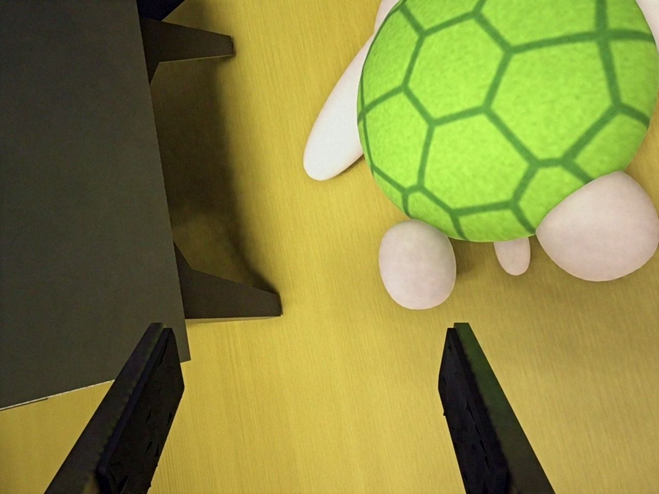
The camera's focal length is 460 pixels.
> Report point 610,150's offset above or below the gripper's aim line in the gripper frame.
up by 28 mm
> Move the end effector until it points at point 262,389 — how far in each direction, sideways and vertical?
left by 58 mm; down by 240 mm
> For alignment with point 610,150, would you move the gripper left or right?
right
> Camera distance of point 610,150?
211 mm
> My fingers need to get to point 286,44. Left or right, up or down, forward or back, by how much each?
left by 33 mm; up by 48 mm; forward by 352 mm
